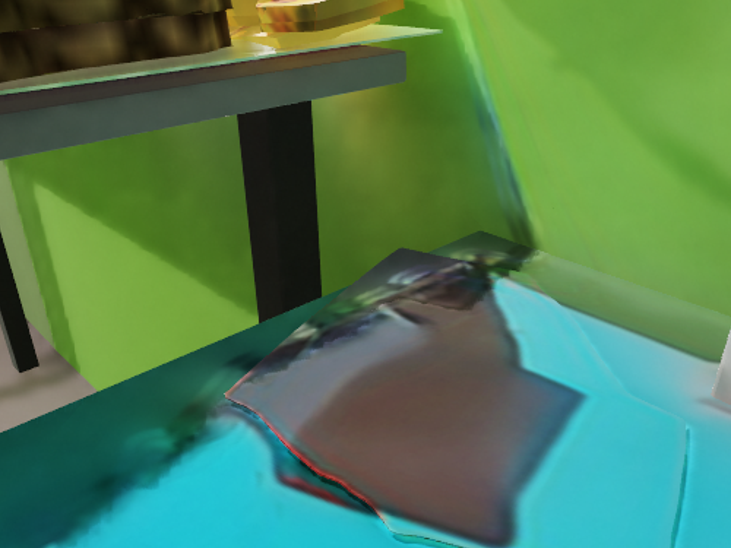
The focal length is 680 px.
Taking depth into account, the surface at (421, 534) and the surface at (550, 319) are 164 millimeters apart.
Seen from the camera, the surface at (421, 534) lies at a depth of 228 millimeters.
The estimated depth of the surface at (427, 477) from the camera is 253 millimeters.
The surface at (519, 363) has a depth from the camera of 320 millimeters.
Seen from the camera, the surface at (667, 541) lies at a depth of 222 millimeters.
In camera coordinates, the surface at (398, 263) has a depth of 422 millimeters.
